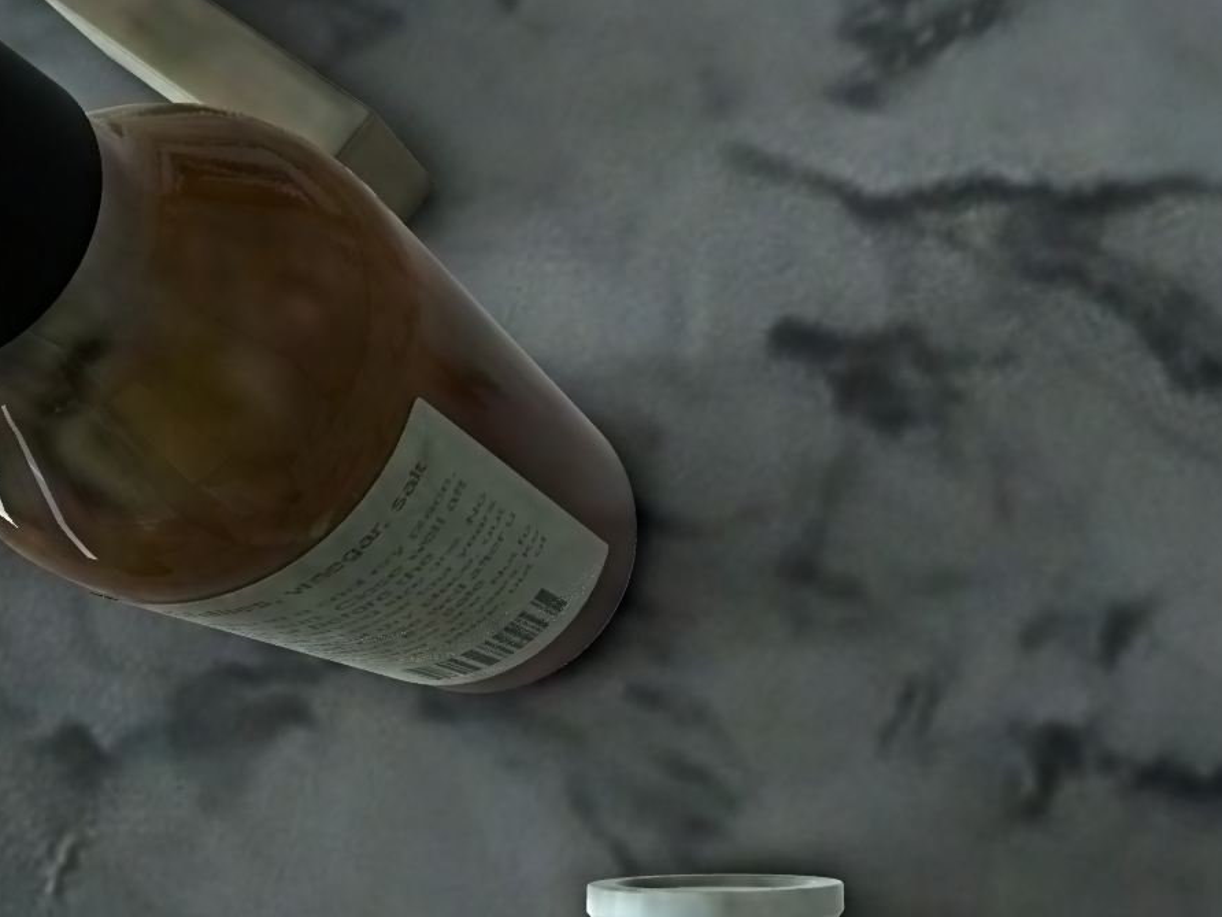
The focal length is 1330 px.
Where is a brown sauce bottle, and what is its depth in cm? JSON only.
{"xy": [171, 392], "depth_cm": 10.9}
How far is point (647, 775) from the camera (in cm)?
20.0
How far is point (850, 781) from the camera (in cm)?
19.5
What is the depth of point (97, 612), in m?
0.225
